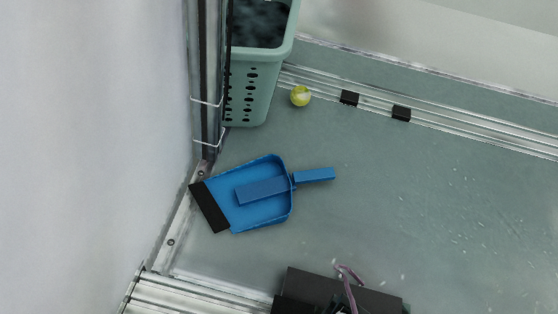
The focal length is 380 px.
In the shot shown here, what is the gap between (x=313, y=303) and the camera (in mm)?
559

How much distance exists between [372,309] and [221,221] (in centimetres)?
26.9

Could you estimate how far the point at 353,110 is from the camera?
2.759 ft

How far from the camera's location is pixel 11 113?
0.237m

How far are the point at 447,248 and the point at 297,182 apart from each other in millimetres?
286

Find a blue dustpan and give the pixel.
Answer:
(215,202)

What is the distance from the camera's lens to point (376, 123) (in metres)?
0.829

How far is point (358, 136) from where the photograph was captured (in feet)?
2.620

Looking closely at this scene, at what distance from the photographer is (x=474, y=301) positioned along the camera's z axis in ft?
2.037

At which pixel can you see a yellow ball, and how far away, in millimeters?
(301, 95), 791 millimeters

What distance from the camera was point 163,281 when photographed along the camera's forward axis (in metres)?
0.571

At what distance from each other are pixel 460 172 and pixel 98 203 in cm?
67.7

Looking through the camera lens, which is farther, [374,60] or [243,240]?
[374,60]

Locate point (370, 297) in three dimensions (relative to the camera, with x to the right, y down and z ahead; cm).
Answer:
(13.7, 21.1, 57.6)

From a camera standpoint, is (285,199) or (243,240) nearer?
(243,240)

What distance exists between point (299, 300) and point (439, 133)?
500 mm

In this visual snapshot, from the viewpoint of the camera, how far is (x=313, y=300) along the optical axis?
1.841 ft

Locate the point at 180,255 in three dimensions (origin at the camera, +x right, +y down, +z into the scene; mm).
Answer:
(-153, 153, 596)

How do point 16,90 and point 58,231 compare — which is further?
point 58,231
